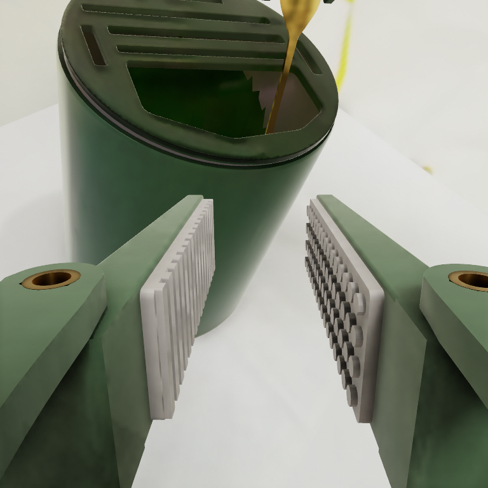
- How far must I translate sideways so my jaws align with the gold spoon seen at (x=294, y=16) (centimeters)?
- Right: 1.7 cm.
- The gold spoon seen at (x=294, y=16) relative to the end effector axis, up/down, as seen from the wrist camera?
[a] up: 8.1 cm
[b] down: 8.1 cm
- [a] up: 8.1 cm
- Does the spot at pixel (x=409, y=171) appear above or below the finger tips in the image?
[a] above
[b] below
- [a] above
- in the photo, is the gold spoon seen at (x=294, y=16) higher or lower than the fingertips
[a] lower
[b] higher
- [b] higher
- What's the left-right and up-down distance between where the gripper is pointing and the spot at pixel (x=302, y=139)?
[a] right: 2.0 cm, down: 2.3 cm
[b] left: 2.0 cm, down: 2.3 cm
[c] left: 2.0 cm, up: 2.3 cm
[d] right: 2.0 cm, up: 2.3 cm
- [d] right: 2.0 cm, up: 2.3 cm
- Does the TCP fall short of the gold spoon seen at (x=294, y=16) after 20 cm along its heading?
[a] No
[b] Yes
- [a] No
